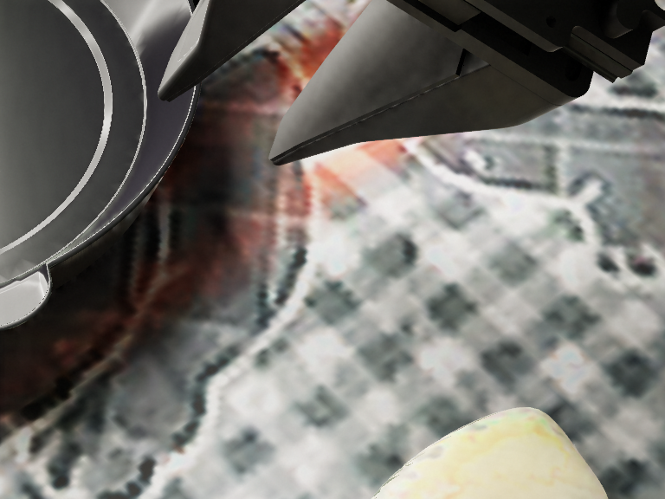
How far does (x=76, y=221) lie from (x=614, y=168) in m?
0.131

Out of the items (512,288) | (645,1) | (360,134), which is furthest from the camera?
(512,288)

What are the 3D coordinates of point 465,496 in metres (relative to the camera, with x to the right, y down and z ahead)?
(0.027, 0.051, 0.455)

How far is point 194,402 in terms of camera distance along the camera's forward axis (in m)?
0.485

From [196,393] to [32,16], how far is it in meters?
0.117

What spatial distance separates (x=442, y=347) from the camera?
0.498 m

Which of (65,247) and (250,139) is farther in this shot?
(250,139)

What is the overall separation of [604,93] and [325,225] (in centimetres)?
8.3

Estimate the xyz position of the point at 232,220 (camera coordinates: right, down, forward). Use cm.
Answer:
(-2.4, -0.7, 51.7)

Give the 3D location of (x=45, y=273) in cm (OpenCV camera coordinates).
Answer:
(-6.2, 0.5, 47.5)

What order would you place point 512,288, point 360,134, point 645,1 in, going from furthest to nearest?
point 512,288
point 360,134
point 645,1

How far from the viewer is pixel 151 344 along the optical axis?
0.494 m

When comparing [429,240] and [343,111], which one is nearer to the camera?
[343,111]

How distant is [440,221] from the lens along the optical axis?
0.521m

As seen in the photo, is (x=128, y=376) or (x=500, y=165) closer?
(x=128, y=376)

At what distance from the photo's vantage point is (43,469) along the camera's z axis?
472mm

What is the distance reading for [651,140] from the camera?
54.1cm

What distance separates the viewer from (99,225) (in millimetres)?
493

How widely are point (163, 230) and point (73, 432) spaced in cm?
5.9

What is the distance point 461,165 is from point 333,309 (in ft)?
0.179

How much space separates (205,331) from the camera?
0.497m

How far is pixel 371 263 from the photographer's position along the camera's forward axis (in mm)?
512

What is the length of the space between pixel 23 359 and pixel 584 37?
14.7cm
